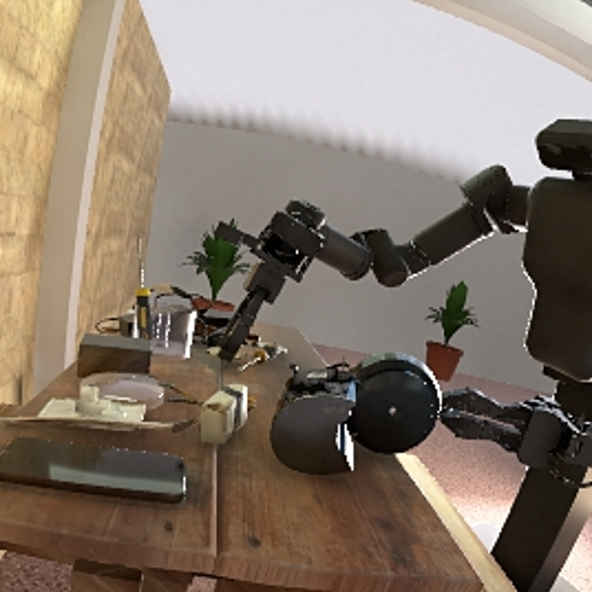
More than 0.2 m between the camera and the black phone at (43, 456)?
[1] No
[2] Yes
Answer: [2]
I'd like the distance from the camera to the dark grey block at (100, 350).
[1] 1.16 m
[2] 0.65 m
Answer: [2]
Is it the point at (38, 277) or the black appliance housing at (316, 427) that's closer to the camera?
[1] the point at (38, 277)
[2] the black appliance housing at (316, 427)
Answer: [2]
quick q: the cream taped box at (228, 409) farther from cam than the point at (58, 12)?
[1] No
[2] Yes
Answer: [1]
What's the camera-distance offset of the point at (71, 301) beyond the point at (266, 557)?
[1] 1.62 m
[2] 0.75 m
[3] 3.48 m
Answer: [1]
Of the clear plastic container at (153, 325) and the point at (164, 509), is the latter farther from the camera?
[1] Yes
[2] No
Answer: [2]
Range to the point at (175, 372)?
[1] 0.39 m
[2] 0.76 m
[3] 1.50 m
[4] 0.20 m
Answer: [2]
what is distance of the point at (385, 573) to the camera
[1] 0.34 m
[2] 0.20 m
Answer: [1]
